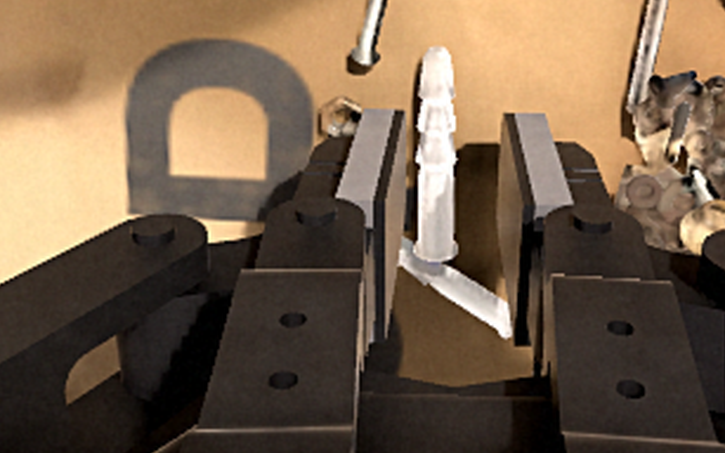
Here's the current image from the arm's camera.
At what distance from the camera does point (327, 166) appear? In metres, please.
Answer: ~0.144 m.
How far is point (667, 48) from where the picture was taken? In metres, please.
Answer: ~0.161 m.
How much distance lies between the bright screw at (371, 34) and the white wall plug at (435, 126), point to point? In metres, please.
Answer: ~0.019 m.
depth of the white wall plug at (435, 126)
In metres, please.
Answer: ~0.163 m.
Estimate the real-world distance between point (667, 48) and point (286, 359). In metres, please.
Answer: ~0.106 m.
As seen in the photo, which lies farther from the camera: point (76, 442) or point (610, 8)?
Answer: Point (610, 8).
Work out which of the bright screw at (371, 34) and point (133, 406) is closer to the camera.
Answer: Point (133, 406).
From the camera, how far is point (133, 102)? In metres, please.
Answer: ~0.172 m.
